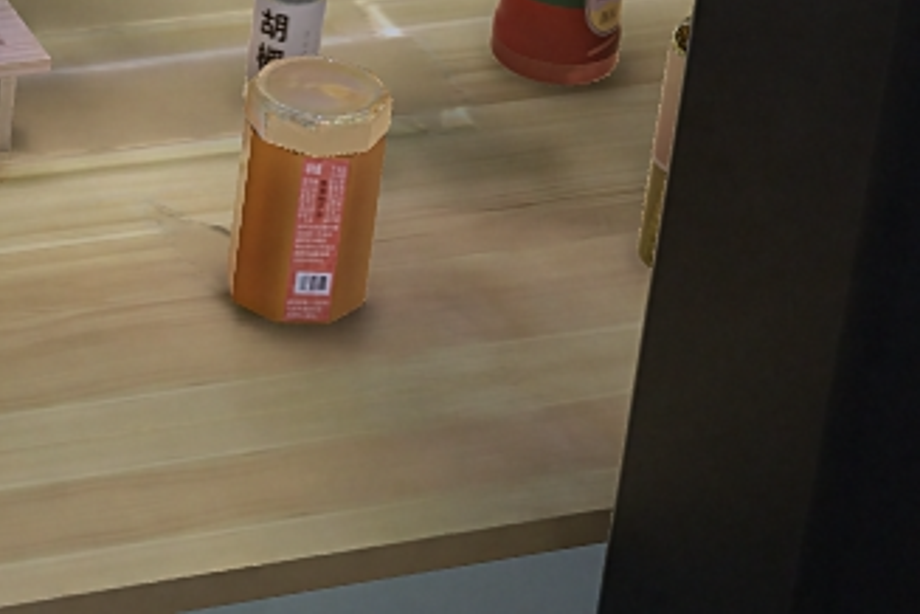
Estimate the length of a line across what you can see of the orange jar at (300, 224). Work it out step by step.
Physical size ≈ 6.9 cm
Opposite edges: (233, 216), (373, 234)
Apparent size = √((373 − 233)² + (234 − 216)²) = 141 px
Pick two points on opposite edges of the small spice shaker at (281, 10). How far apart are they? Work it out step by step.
Physical size ≈ 3.8 cm
Opposite edges: (253, 7), (325, 16)
Apparent size = √((325 − 253)² + (16 − 7)²) = 73 px
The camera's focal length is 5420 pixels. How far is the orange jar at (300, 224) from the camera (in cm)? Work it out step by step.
Depth = focal length × physical size / apparent size = 5420 × 6.9 / 141 = 265.2 cm
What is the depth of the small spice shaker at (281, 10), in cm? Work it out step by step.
Depth = focal length × physical size / apparent size = 5420 × 3.8 / 73 = 282.1 cm
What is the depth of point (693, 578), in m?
2.38
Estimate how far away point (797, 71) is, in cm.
224.2
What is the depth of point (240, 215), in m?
2.63
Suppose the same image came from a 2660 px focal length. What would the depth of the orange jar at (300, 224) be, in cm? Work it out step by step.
Depth = focal length × physical size / apparent size = 2660 × 6.9 / 141 = 130.2 cm
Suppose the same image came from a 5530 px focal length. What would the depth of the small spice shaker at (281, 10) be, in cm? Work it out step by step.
Depth = focal length × physical size / apparent size = 5530 × 3.8 / 73 = 287.9 cm
